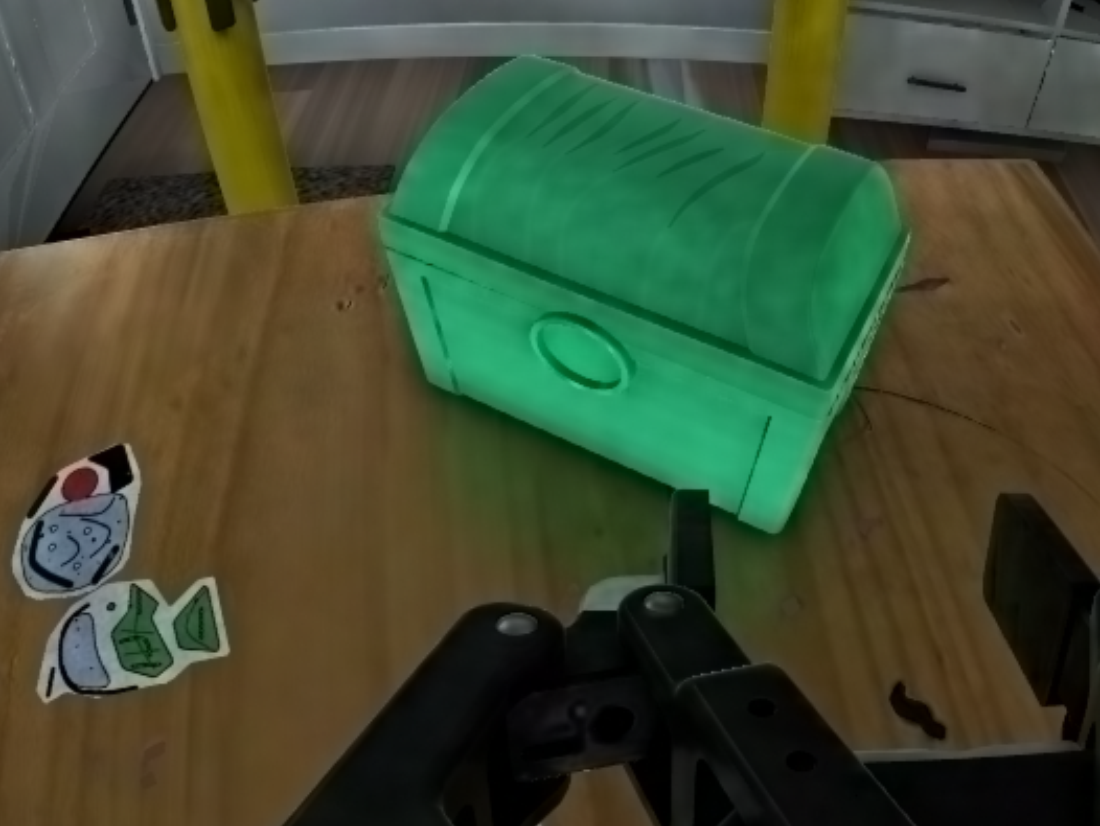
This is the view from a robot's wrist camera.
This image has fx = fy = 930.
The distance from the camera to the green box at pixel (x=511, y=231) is 23.9 cm.
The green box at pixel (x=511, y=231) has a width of 13.1 cm.
